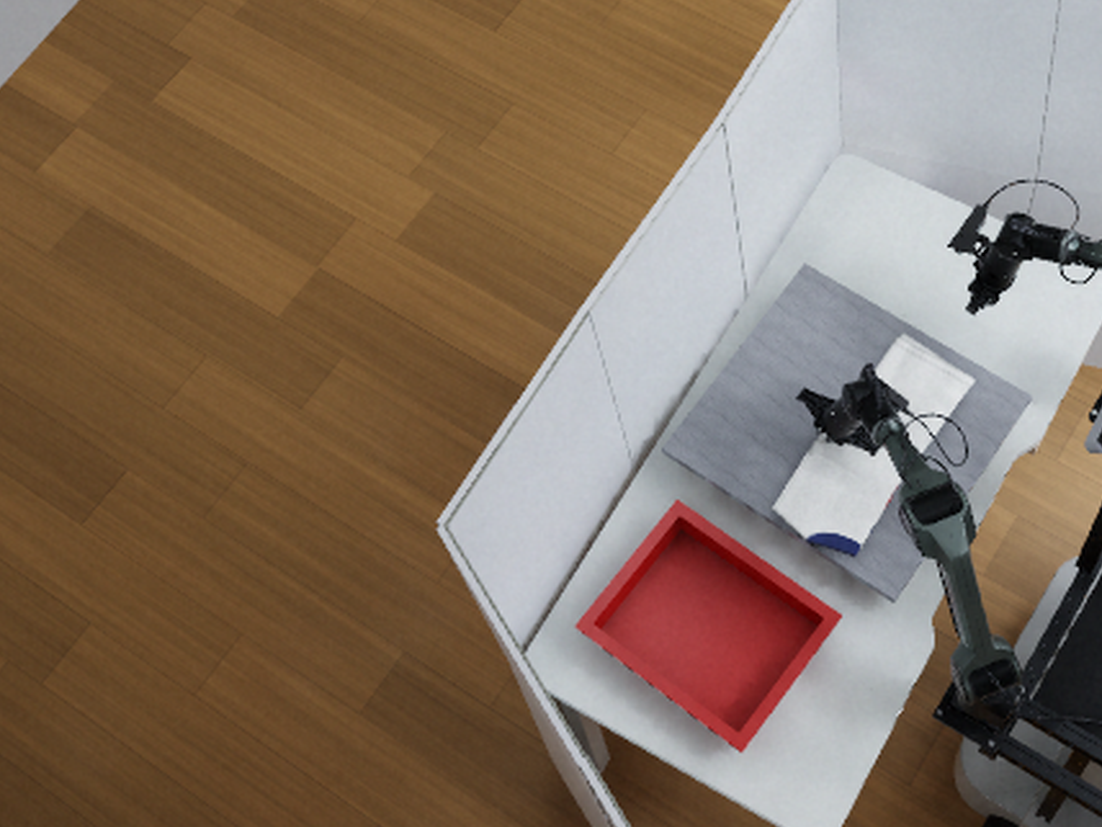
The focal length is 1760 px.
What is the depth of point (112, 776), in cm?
366.9
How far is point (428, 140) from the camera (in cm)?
441.3
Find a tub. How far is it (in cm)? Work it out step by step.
Position in the image: (663, 624)
Edges: (628, 561), (792, 684)
Apparent size = sqrt((792 - 628)^2 + (684 - 561)^2) = 205 px
Real size ≈ 34.5 cm
Depth = focal length * real size / apparent size = 1760 * 34.5 / 205 = 296.2 cm
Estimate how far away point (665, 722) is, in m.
2.92
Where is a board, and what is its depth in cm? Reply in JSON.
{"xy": [740, 410], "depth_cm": 310.5}
